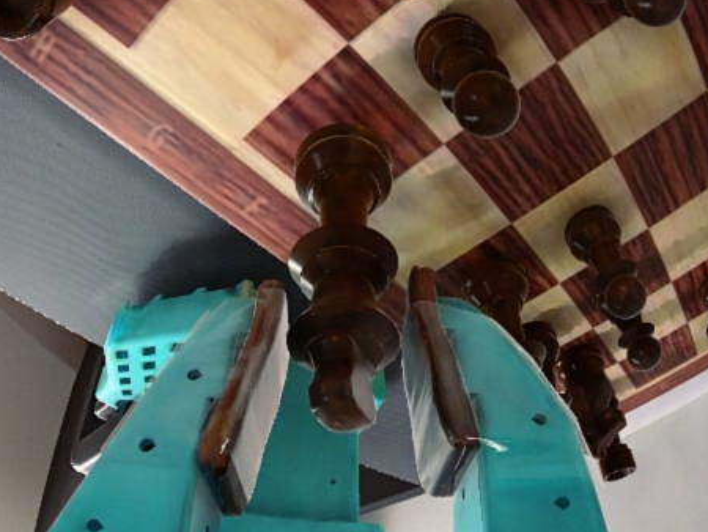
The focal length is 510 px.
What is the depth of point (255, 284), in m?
0.17
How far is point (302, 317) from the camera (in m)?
0.06
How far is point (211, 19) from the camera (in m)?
0.09
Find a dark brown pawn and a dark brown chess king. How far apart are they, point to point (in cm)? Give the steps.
Dark brown pawn: at (453, 36), depth ≈ 8.1 cm
Dark brown chess king: at (329, 257), depth ≈ 7.1 cm
Difference in the image plane ≈ 4.4 cm
Depth difference = 8.1 − 7.1 = 1.0 cm
Distance = √(difference in the image plane² + depth difference²) = √(4.4² + 1.0²) = 4.5 cm
